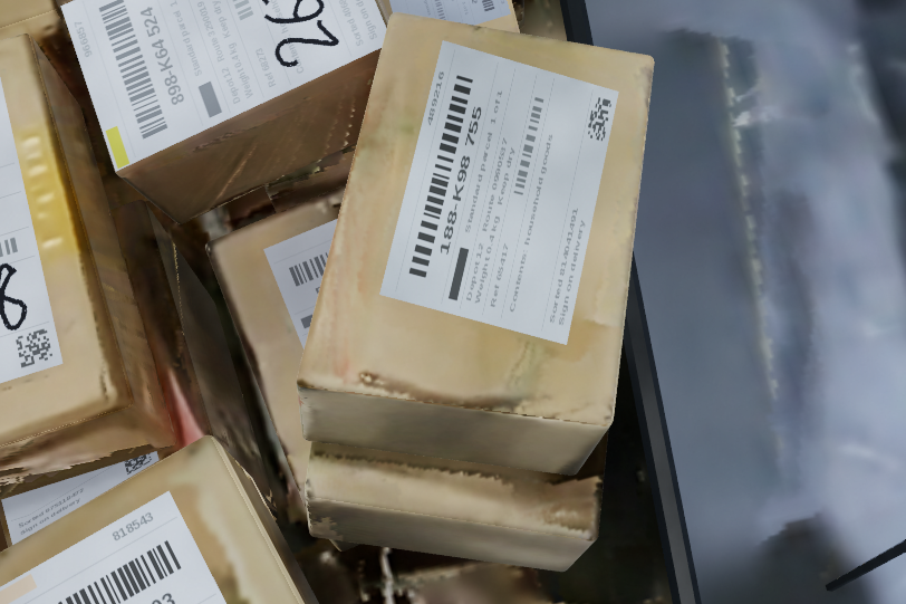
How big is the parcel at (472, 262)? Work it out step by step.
Actual size ≈ 16.0 cm
Opposite edges: (447, 458), (503, 30)
Size in the image = √((503 - 447)² + (458 - 30)²) = 432 px
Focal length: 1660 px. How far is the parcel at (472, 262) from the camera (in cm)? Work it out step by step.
Distance = focal length · actual size / size in the image = 1660 · 16.0 / 432 = 61.5 cm
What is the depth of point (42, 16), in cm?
70.9
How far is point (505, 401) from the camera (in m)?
0.56
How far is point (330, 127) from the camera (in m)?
0.72
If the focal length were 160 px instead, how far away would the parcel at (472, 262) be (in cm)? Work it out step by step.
Distance = focal length · actual size / size in the image = 160 · 16.0 / 432 = 5.9 cm
